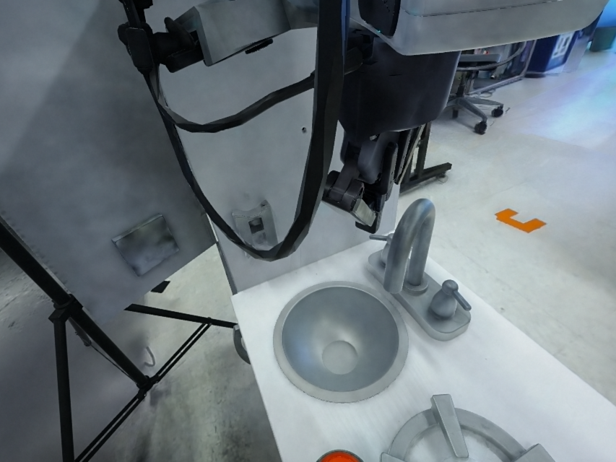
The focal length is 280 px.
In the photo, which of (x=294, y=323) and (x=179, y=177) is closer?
(x=294, y=323)

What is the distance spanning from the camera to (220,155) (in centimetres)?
30.3

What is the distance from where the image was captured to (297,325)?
39.6 centimetres

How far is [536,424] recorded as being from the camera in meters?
0.259

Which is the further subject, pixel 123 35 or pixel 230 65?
pixel 230 65

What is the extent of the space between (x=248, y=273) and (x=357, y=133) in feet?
0.962

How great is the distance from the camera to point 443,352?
0.320 metres

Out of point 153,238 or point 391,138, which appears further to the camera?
point 153,238

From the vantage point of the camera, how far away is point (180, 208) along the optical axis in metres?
0.550

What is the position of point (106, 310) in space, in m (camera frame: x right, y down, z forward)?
(-0.350, 0.138, 0.497)

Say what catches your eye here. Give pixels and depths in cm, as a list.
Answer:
- faucet handle (440,299): 32.5 cm
- grey faucet (417,224): 25.7 cm
- grey sink bowl (310,346): 39.8 cm

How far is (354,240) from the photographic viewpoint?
1.547ft

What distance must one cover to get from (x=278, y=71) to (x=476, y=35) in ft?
0.790

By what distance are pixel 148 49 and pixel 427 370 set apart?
35.9 cm

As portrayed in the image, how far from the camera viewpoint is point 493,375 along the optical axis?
0.969ft

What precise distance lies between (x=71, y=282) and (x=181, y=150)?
1.415 ft

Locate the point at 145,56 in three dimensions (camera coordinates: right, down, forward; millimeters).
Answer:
(-76, -82, 134)

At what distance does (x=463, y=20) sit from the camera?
0.077 metres
